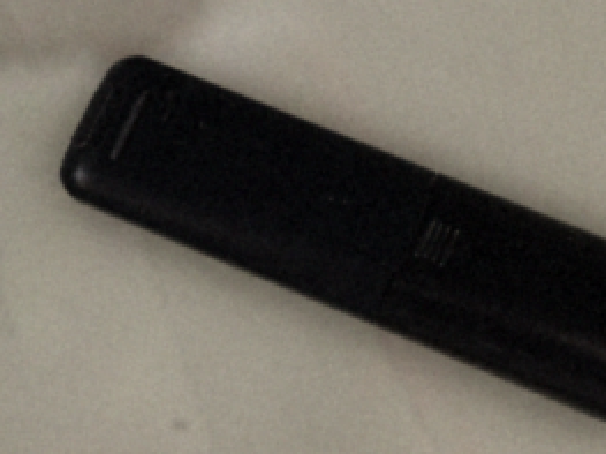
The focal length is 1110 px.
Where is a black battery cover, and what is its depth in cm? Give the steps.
Location: (443, 289)
Edges: (508, 377), (569, 224)
Size in the image = √((569 - 508)² + (377 - 224)²) = 165 px
Real size ≈ 3.6 cm
Depth = focal length · real size / size in the image = 1110 · 3.6 / 165 = 24.2 cm
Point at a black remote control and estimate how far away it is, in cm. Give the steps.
Location: (323, 220)
Edges: (332, 308), (396, 156)
Size in the image = √((396 - 332)² + (308 - 156)²) = 165 px
Real size ≈ 3.7 cm
Depth = focal length · real size / size in the image = 1110 · 3.7 / 165 = 24.9 cm
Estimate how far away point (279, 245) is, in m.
0.242
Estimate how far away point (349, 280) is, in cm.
24.0
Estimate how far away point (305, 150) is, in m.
0.247
